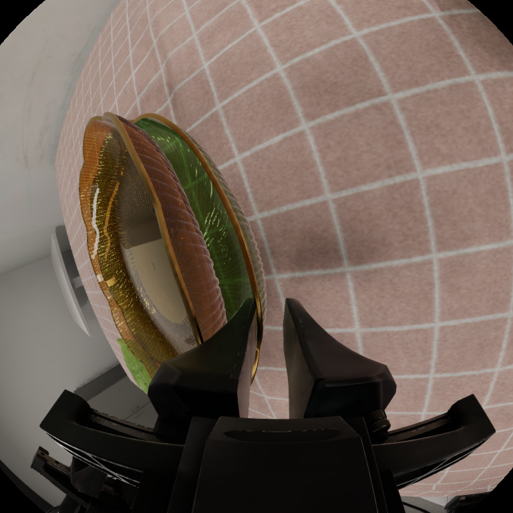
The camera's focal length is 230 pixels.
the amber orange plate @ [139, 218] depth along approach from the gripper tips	6.4 cm.
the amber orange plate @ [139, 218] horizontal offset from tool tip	10.7 cm left.
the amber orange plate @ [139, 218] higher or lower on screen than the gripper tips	Higher.
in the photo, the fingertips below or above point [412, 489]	Above.
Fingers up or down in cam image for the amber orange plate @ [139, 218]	Up.
